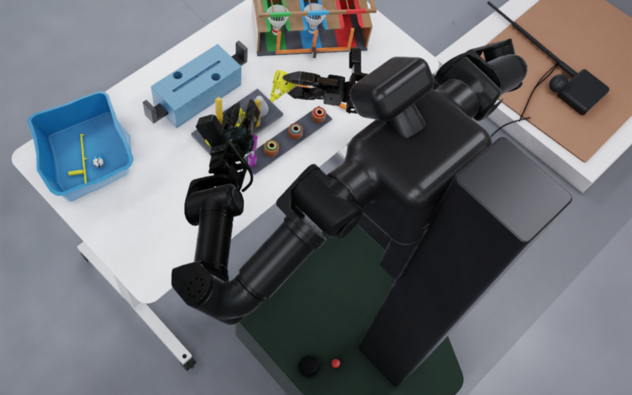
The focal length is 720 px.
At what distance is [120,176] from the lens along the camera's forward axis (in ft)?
6.394

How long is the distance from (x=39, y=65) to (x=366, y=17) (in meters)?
1.605

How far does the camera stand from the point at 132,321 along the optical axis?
2592 millimetres

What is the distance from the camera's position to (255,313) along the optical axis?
7.606ft

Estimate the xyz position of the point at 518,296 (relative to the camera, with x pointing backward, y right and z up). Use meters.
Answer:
(-2.781, 0.784, -0.384)

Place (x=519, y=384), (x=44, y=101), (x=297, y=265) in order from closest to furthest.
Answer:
(x=297, y=265) < (x=519, y=384) < (x=44, y=101)

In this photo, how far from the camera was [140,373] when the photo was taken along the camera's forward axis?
2.510m

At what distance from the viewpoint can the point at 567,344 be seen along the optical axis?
2709 millimetres

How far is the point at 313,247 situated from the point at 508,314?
5.124 ft

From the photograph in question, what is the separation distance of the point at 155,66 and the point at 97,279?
915 millimetres

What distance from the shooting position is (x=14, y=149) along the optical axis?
2875 mm

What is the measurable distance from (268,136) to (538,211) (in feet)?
3.198

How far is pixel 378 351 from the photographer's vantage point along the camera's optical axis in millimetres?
2174

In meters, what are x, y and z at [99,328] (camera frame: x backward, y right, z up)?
(-2.570, -0.778, -0.468)

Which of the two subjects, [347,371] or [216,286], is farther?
[347,371]

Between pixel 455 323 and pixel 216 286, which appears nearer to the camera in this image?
pixel 216 286

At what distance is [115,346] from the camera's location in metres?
2.545

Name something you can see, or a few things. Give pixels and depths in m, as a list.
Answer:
- yellow-green shuttlecock skirt [282,83]: 1.881 m
- black square block [574,90]: 3.089 m
- blue rectangular box [202,89]: 2.028 m
- blue bin [103,136]: 2.022 m
